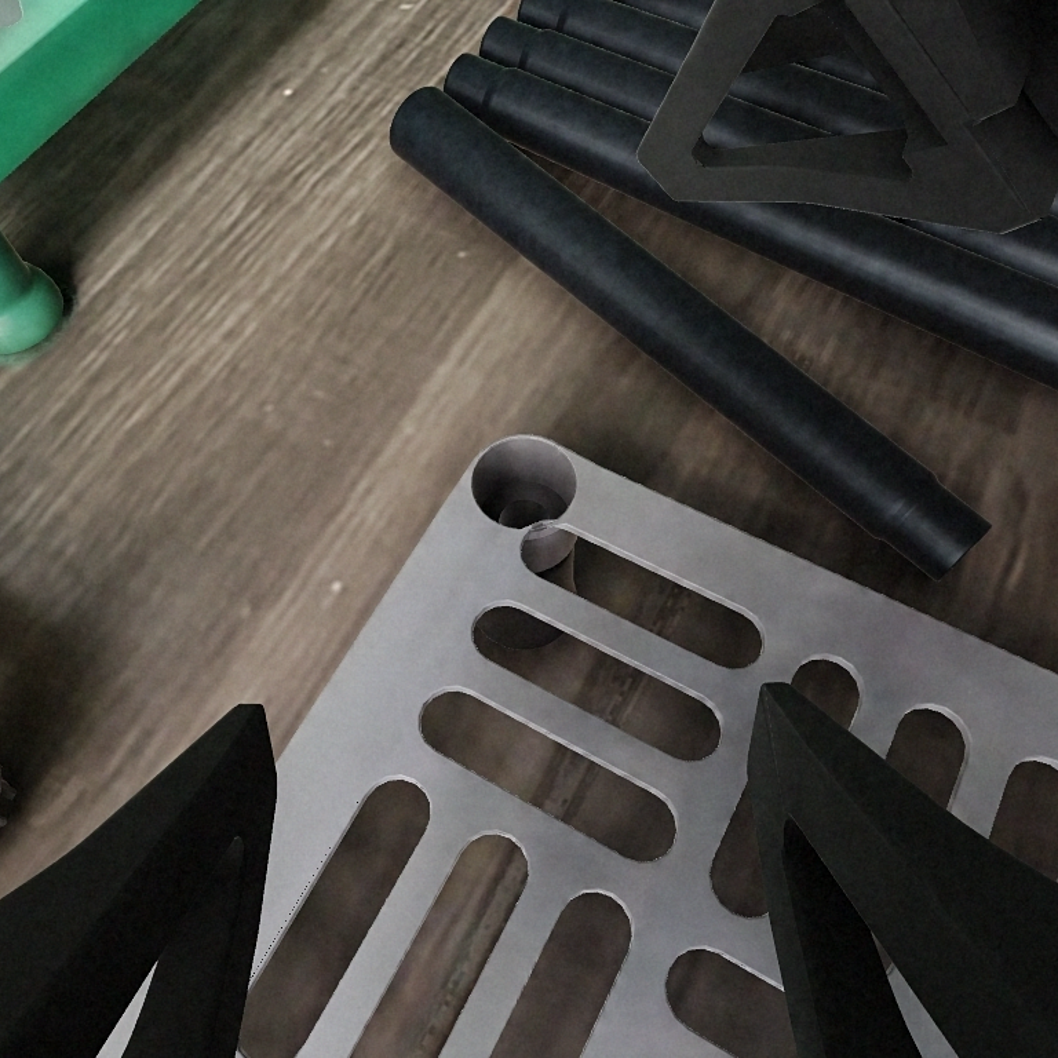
Input: will need to grip the long black tube at (911,492), how wide is it
(in m) No need to be exact.
Output: 0.02 metres.
Input: Give the true size of the long black tube at (911,492) along its longest axis. (in m) No need to be exact.
Output: 0.21 metres.
